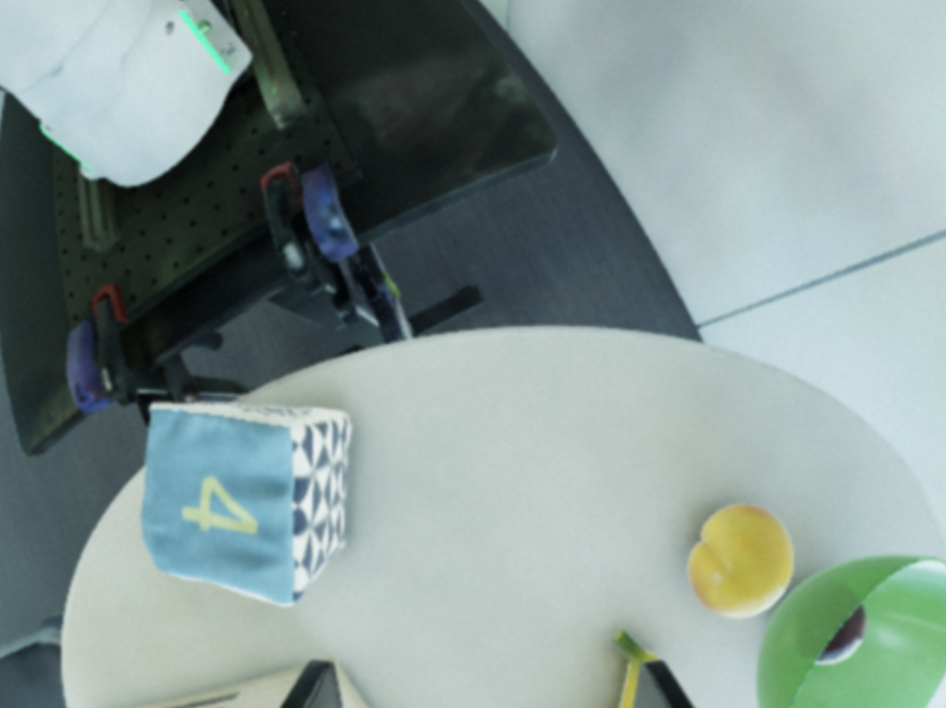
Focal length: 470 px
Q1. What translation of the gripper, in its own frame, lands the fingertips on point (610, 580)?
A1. right: 7.2 cm; down: 2.6 cm; forward: 12.1 cm

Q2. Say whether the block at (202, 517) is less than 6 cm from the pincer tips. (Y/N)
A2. N

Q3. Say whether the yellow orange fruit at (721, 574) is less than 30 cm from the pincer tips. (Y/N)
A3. Y

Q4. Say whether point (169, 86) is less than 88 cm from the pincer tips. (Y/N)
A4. Y

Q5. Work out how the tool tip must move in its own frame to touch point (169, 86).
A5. left: 22.4 cm; up: 29.9 cm; forward: 11.3 cm

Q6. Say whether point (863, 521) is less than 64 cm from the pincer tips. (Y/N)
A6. Y

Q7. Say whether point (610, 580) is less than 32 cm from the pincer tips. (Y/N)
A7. Y

